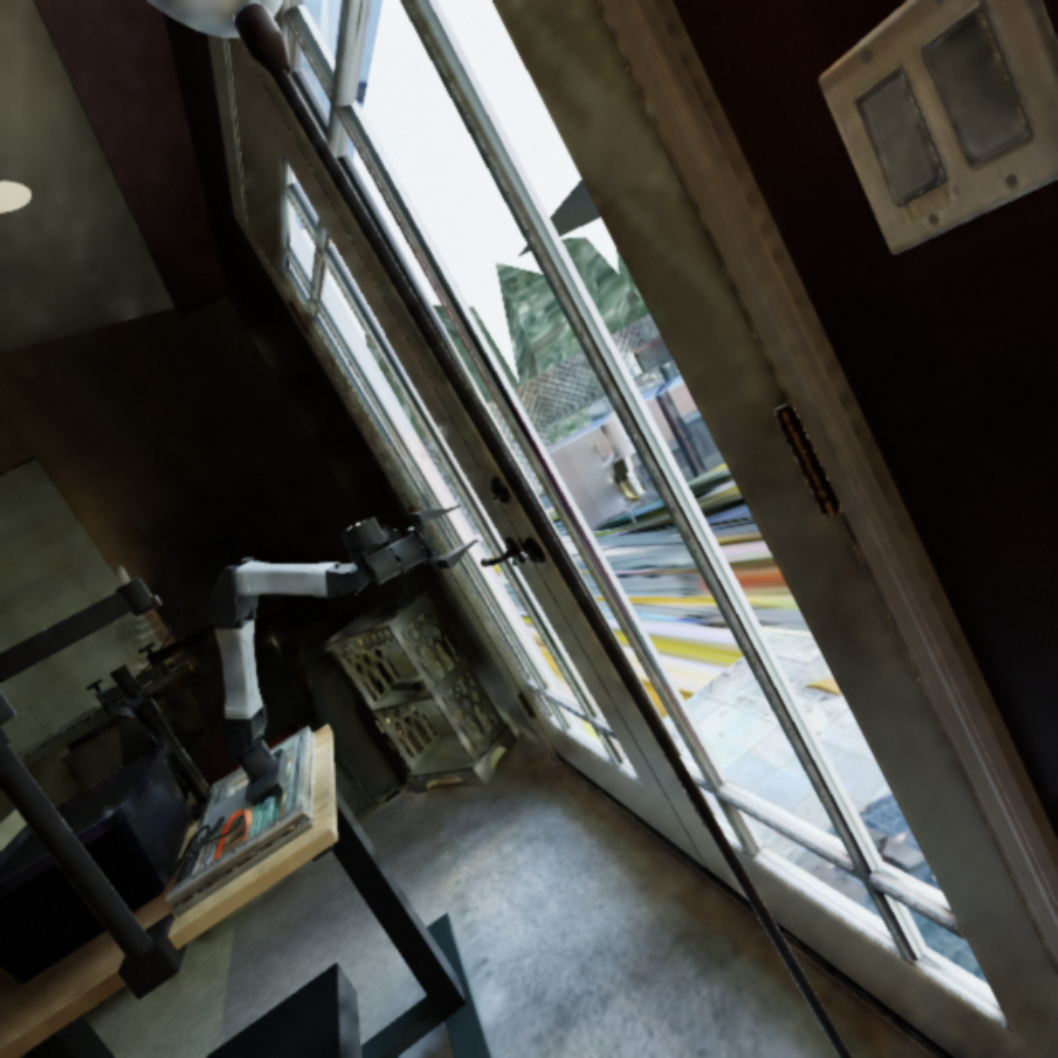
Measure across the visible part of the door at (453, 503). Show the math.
Physical span ≈ 202.7 cm
Opposite edges: (236, 120), (623, 804)
Apparent span = √((623 - 236)² + (804 - 120)²) = 786 px
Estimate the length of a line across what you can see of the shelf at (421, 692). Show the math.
Physical span ≈ 80.4 cm
Opposite edges: (368, 610), (481, 785)
Apparent span = √((481 - 368)² + (785 - 610)²) = 208 px
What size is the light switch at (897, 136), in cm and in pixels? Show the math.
Physical span ≈ 6.5 cm
Opposite edges: (876, 84), (920, 193)
Apparent span = √((920 - 876)² + (193 - 84)²) = 118 px
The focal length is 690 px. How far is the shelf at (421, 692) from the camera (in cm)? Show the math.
Distance = focal length × physical span / apparent span = 690 × 80.4 / 208 = 266.7 cm
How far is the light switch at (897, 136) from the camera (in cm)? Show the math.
Distance = focal length × physical span / apparent span = 690 × 6.5 / 118 = 38.0 cm
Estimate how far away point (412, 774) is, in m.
2.84
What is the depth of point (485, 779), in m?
2.64
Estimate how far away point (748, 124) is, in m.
0.49
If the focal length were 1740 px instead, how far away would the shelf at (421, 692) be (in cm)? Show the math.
Distance = focal length × physical span / apparent span = 1740 × 80.4 / 208 = 672.6 cm
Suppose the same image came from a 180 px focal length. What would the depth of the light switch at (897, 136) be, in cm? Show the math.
Distance = focal length × physical span / apparent span = 180 × 6.5 / 118 = 9.9 cm
